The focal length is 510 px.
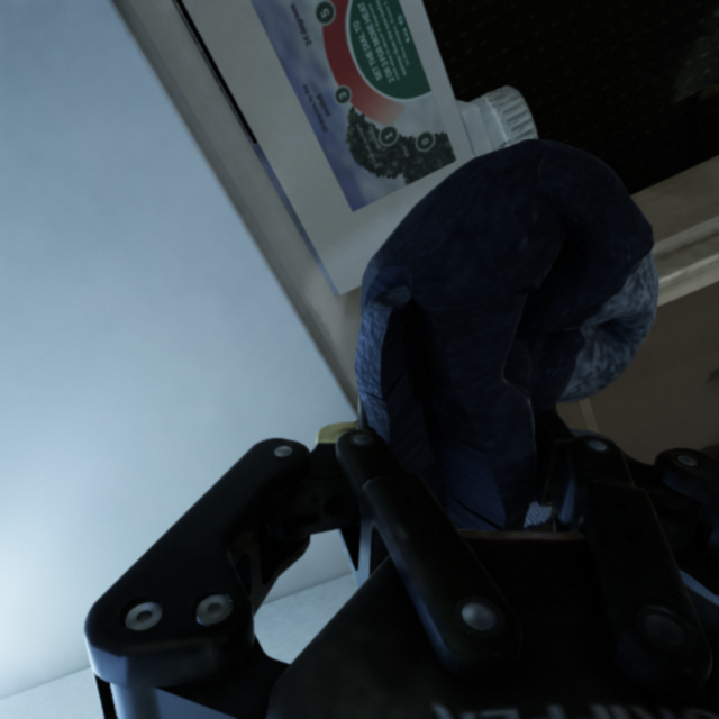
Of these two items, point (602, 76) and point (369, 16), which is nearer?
point (369, 16)

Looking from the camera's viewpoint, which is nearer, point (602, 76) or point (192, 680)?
point (192, 680)

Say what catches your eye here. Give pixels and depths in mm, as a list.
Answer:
- dark sock (569, 273): 123 mm

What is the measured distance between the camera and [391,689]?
6.7 cm

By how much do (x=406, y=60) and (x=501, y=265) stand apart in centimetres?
24.6

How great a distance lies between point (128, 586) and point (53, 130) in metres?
0.15

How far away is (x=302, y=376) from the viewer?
0.21m

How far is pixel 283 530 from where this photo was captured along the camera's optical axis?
0.390ft

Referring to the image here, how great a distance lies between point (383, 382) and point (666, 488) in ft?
0.23

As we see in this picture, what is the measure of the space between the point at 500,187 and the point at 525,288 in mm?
24

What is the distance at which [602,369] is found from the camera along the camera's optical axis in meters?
0.15

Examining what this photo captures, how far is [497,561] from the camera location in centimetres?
8.9

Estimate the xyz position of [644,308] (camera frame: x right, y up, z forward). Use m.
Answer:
(0.075, 0.013, 0.134)

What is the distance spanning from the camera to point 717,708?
66 millimetres

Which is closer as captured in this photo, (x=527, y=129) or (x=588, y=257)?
(x=588, y=257)

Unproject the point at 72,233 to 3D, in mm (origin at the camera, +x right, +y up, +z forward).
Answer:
(-101, 45, 180)

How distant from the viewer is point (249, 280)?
191 millimetres

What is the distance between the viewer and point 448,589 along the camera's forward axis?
74mm
